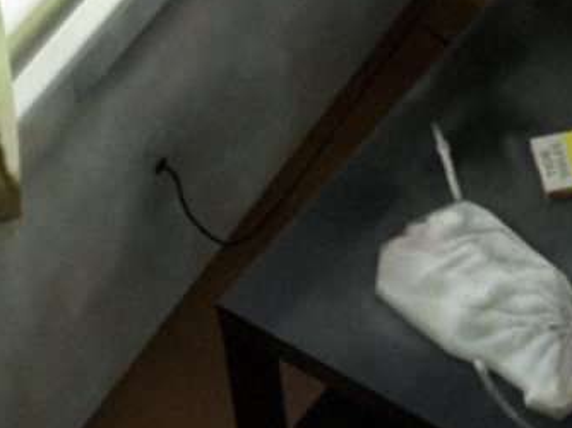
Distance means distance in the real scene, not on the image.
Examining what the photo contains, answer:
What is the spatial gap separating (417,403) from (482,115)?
49.0 centimetres

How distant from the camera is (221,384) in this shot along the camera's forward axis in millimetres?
4977

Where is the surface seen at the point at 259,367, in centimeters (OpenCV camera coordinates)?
(-3.6, 20.6, 458.5)

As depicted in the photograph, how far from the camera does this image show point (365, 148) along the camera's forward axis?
15.264ft

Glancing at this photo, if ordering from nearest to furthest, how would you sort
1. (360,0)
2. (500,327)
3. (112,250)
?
(500,327) → (112,250) → (360,0)

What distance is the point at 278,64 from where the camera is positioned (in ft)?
16.576

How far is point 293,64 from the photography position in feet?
16.746

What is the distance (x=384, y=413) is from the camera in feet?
14.511

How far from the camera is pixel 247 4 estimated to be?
4.868m

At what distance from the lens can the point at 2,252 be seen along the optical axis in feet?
14.723

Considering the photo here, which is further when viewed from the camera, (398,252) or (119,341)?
(119,341)

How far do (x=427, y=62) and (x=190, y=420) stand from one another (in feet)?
2.494

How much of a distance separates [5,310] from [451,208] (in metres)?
0.612

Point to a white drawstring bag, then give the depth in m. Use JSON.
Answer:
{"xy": [502, 322], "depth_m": 4.393}

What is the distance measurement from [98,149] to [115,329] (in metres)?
0.384

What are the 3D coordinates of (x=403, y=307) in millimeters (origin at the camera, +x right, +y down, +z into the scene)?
(154, 122, 4460)

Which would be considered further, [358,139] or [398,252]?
[358,139]

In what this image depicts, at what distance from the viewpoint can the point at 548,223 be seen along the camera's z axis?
4554 mm
